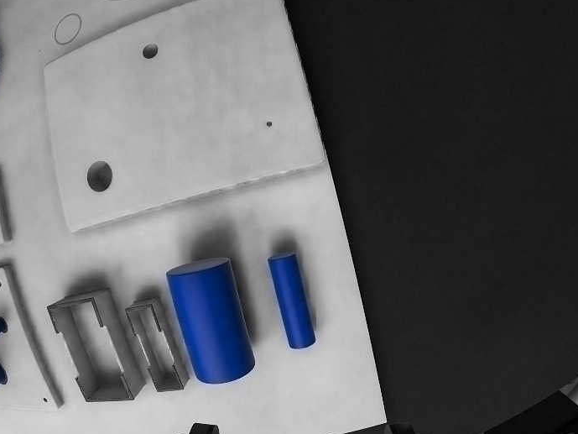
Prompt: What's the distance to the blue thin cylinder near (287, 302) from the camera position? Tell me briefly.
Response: Roughly 6.8 inches from the viewpoint.

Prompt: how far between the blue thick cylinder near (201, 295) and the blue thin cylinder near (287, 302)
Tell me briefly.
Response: Somewhere around 1.7 inches.

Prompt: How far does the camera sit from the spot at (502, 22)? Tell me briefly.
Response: 6.9 inches, roughly.

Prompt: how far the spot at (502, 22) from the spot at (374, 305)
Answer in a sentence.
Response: That's roughly 8.0 inches.

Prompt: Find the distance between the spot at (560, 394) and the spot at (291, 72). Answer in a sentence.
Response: They're about 22.4 inches apart.

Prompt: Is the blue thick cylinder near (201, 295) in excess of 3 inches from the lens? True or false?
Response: True.

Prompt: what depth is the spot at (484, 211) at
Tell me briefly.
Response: 7.4 inches.

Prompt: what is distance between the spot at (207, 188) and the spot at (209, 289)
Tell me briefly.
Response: About 1.9 inches.

